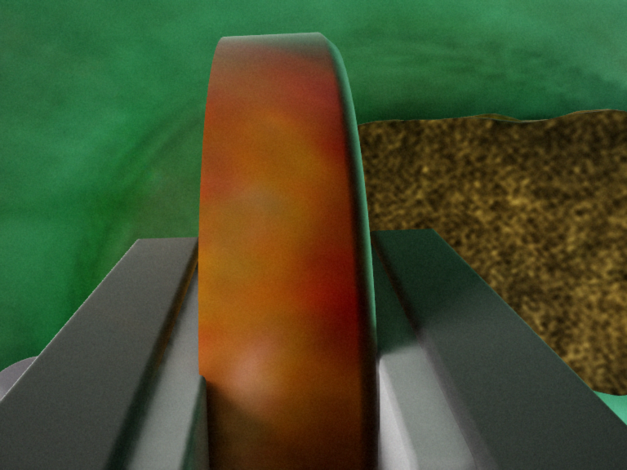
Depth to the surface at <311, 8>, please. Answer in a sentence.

The distance from the camera to the surface at <311, 8> is 7 inches.

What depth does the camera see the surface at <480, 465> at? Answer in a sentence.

The picture puts the surface at <480, 465> at a depth of 1 inch.

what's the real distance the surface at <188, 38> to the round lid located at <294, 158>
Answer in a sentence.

The distance separating the surface at <188, 38> and the round lid located at <294, 158> is roughly 6 inches.

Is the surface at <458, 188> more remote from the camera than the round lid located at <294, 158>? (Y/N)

Y

